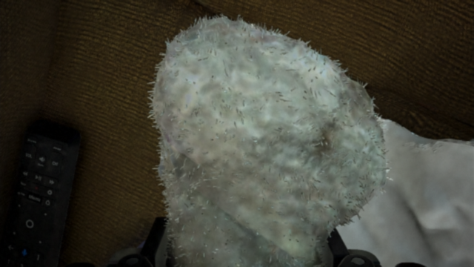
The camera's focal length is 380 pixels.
For alignment with the remote control, the direction of travel is left.
Along the gripper's pointing direction, the remote control lies ahead of the fingertips by 11.8 centimetres.
